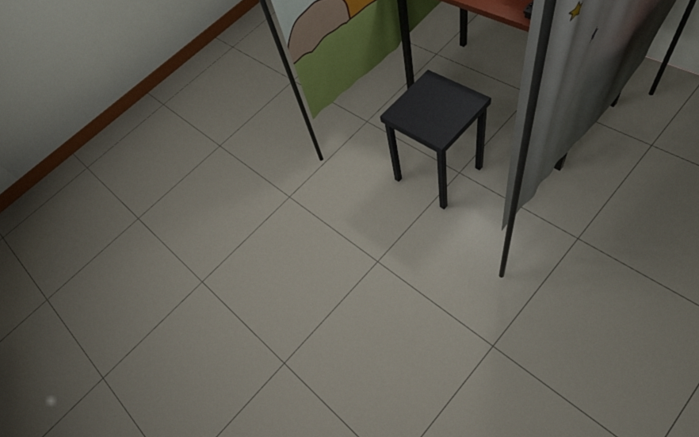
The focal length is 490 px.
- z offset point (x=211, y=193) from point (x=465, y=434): 0.82 meters
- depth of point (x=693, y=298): 1.90 meters
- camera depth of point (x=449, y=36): 2.89 meters
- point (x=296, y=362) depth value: 2.04 meters
